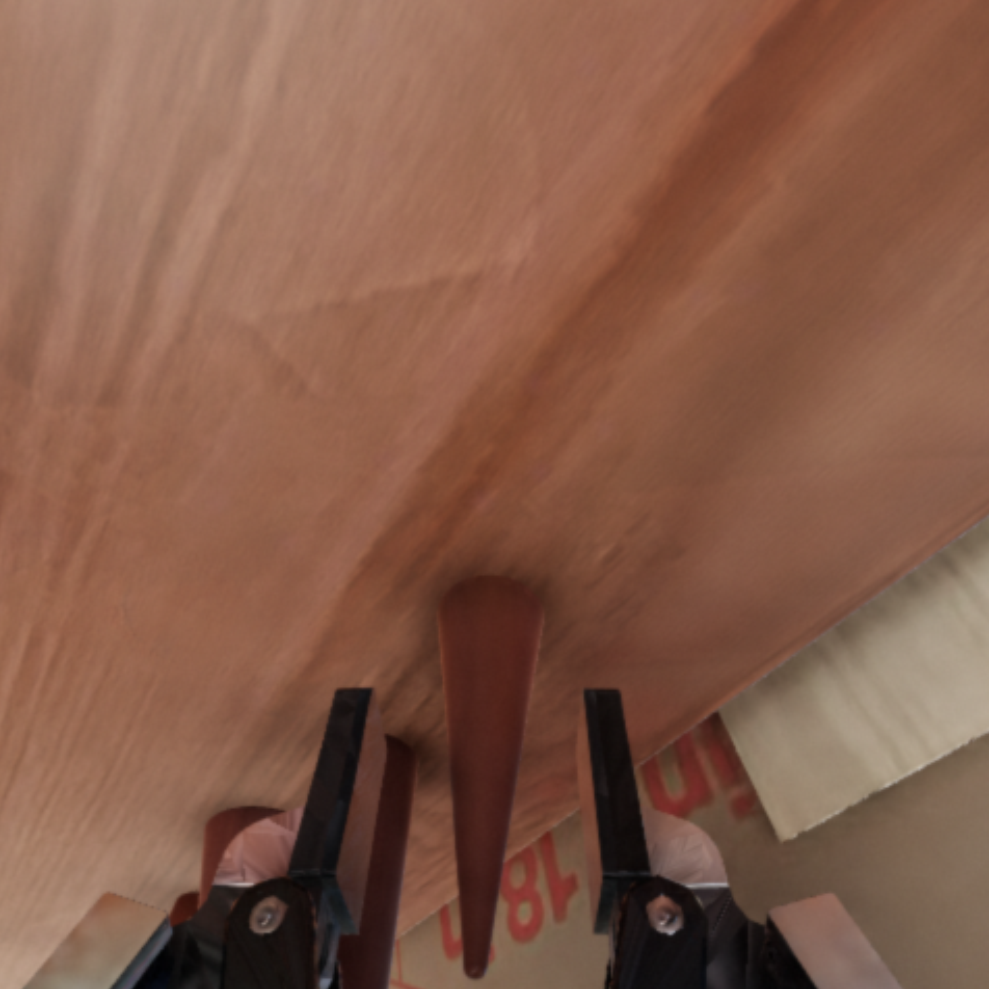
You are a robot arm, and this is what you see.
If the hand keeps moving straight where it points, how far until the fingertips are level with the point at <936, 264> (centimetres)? 2.6 centimetres
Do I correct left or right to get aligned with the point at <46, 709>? left
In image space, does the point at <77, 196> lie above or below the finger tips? above
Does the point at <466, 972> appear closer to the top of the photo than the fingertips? no
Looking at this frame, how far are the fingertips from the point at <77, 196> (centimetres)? 10.9 centimetres
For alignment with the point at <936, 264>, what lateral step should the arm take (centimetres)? 7.4 centimetres to the right
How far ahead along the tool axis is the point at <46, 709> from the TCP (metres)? 0.027 metres
